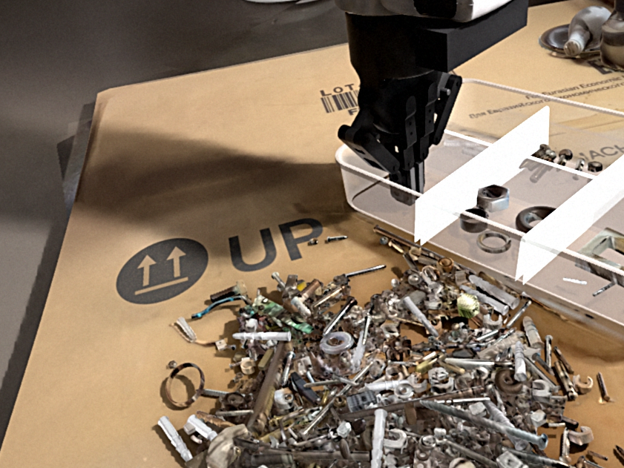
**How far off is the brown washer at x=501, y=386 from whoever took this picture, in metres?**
approx. 0.378 meters

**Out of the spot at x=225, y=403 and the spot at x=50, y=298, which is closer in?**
the spot at x=225, y=403

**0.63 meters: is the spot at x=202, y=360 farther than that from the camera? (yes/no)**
no

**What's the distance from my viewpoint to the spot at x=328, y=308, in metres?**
approx. 0.468 meters

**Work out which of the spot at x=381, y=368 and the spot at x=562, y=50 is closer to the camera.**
the spot at x=381, y=368

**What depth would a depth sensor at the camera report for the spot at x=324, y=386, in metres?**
approx. 0.402 meters

